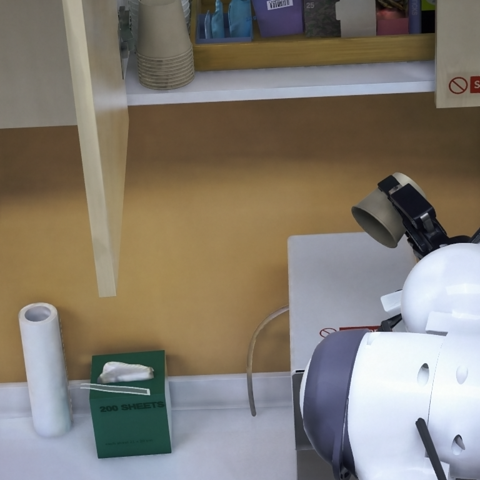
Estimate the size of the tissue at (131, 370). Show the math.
Physical size ≈ 8.0 cm
Edge pixels: (101, 373), (153, 369)
Size in the image = sqrt((153 - 101)^2 + (373 - 369)^2) = 52 px
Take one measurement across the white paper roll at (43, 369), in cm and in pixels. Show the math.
Physical size ≈ 6.6 cm
Edge pixels: (26, 372), (66, 367)
Size in the image = sqrt((66 - 26)^2 + (372 - 367)^2) = 40 px
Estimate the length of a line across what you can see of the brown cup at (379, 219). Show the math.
Physical size ≈ 6.6 cm
Edge pixels: (363, 198), (398, 242)
Size in the image = sqrt((398 - 363)^2 + (242 - 198)^2) = 56 px
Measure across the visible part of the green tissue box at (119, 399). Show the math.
Physical size ≈ 16.2 cm
Edge pixels: (116, 353), (124, 456)
Size in the image = sqrt((124 - 116)^2 + (456 - 353)^2) = 103 px
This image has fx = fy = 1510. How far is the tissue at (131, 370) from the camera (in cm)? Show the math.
Depth = focal length * physical size / size in the image = 1510 * 8.0 / 52 = 232.3 cm
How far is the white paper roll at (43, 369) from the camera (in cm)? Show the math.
Depth = focal length * physical size / size in the image = 1510 * 6.6 / 40 = 249.2 cm
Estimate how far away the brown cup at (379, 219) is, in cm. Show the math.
Depth = focal length * physical size / size in the image = 1510 * 6.6 / 56 = 178.0 cm
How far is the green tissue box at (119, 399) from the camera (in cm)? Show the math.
Depth = focal length * physical size / size in the image = 1510 * 16.2 / 103 = 237.5 cm
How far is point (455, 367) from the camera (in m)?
1.145
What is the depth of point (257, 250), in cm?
232.0
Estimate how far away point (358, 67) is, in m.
1.892
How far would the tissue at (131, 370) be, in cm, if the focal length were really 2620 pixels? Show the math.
Depth = focal length * physical size / size in the image = 2620 * 8.0 / 52 = 403.1 cm
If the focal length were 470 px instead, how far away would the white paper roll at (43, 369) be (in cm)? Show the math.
Depth = focal length * physical size / size in the image = 470 * 6.6 / 40 = 77.5 cm
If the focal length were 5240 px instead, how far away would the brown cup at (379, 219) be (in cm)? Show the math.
Depth = focal length * physical size / size in the image = 5240 * 6.6 / 56 = 617.6 cm
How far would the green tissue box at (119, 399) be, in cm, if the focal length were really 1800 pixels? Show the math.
Depth = focal length * physical size / size in the image = 1800 * 16.2 / 103 = 283.1 cm
